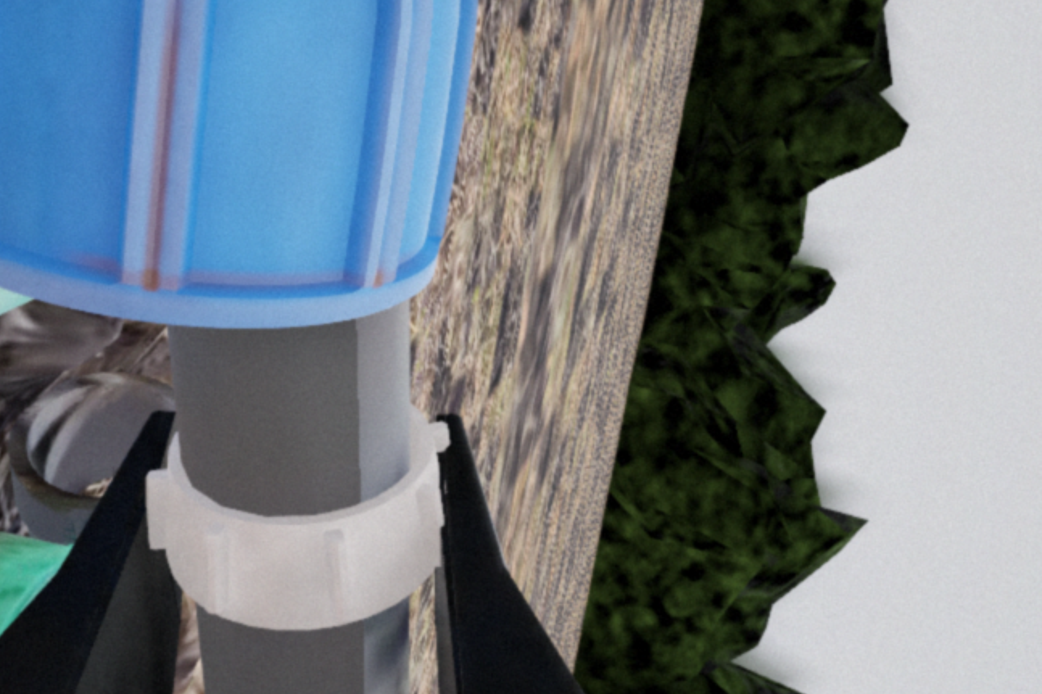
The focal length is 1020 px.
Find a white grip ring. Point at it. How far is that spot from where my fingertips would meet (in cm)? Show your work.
Where the fingertips would meet: at (315, 487), depth ≈ 13.9 cm
White grip ring: at (369, 553), depth ≈ 10.9 cm
Ahead = object depth − fingertip depth = 10.9 − 13.9 = -3.0 cm
Right of the fingertips ≈ 0.9 cm
Down from the fingertips ≈ 0.3 cm
Total distance = √(ahead² + right² + down²) = √((-3.0)² + 0.9² + 0.3²) = 3.1 cm
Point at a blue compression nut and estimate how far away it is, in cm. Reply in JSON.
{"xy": [129, 78], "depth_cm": 7.7}
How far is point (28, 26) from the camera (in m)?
0.077
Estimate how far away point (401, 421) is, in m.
0.112
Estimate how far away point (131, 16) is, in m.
0.076
